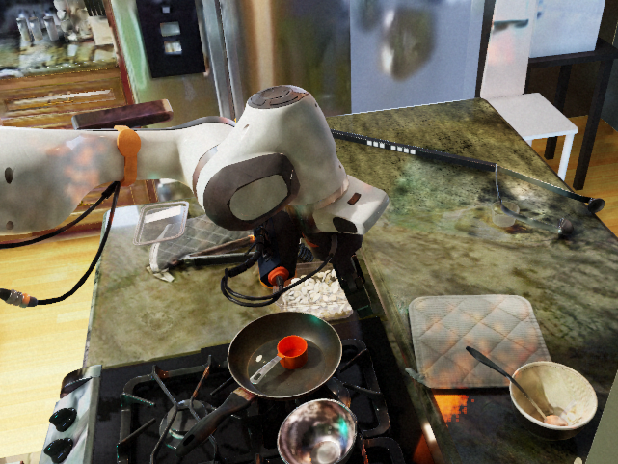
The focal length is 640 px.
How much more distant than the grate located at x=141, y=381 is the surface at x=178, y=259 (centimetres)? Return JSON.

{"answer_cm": 28.7}

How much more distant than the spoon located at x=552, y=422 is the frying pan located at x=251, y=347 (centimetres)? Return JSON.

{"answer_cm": 30.4}

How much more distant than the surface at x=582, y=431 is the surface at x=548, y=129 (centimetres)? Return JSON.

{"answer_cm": 159.9}

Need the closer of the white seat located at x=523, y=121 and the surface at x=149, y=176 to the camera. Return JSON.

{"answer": "surface at x=149, y=176"}

